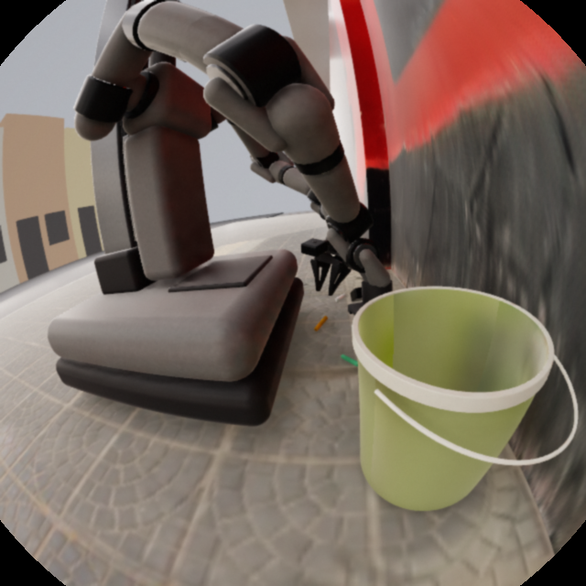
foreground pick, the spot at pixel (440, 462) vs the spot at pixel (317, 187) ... spot at pixel (440, 462)
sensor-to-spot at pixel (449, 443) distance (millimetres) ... 114
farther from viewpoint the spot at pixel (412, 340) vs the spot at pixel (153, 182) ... spot at pixel (153, 182)
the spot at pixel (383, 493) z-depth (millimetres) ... 208
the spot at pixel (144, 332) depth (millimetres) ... 289
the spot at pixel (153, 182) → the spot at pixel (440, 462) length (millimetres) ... 519
